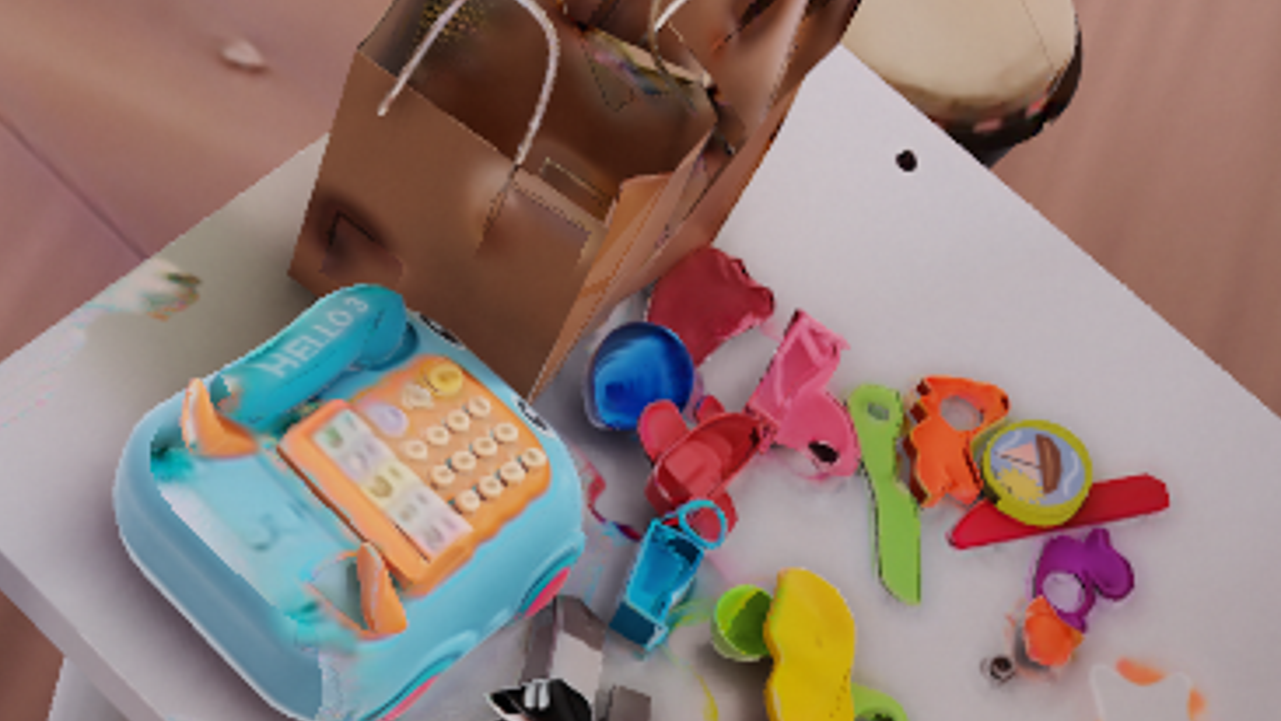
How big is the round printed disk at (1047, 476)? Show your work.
True span ≈ 4.5 cm
Endpoints: (987, 446), (1084, 495)
Span in pixels = √((1084 - 987)² + (495 - 446)²) = 109 px
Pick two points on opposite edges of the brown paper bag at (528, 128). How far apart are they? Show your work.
True span ≈ 14.3 cm
Endpoints: (380, 17), (664, 230)
Span in pixels = √((664 - 380)² + (230 - 17)²) = 355 px
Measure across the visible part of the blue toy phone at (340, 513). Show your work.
True span ≈ 15.3 cm
Endpoints: (203, 636), (496, 376)
Span in pixels = √((496 - 203)² + (636 - 376)²) = 392 px
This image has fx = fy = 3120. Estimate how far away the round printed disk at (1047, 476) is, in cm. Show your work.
Depth = focal length · true span / span in pixels = 3120 · 4.5 / 109 = 128.8 cm
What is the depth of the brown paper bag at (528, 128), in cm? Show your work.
Depth = focal length · true span / span in pixels = 3120 · 14.3 / 355 = 125.7 cm
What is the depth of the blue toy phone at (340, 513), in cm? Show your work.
Depth = focal length · true span / span in pixels = 3120 · 15.3 / 392 = 121.8 cm
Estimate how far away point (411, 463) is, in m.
1.17
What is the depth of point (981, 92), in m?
1.80
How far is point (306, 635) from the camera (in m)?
1.13
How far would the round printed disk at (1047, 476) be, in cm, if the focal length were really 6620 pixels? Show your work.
Depth = focal length · true span / span in pixels = 6620 · 4.5 / 109 = 273.3 cm
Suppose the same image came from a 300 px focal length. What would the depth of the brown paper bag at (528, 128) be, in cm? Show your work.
Depth = focal length · true span / span in pixels = 300 · 14.3 / 355 = 12.1 cm
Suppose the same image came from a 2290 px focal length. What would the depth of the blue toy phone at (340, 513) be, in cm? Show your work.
Depth = focal length · true span / span in pixels = 2290 · 15.3 / 392 = 89.4 cm
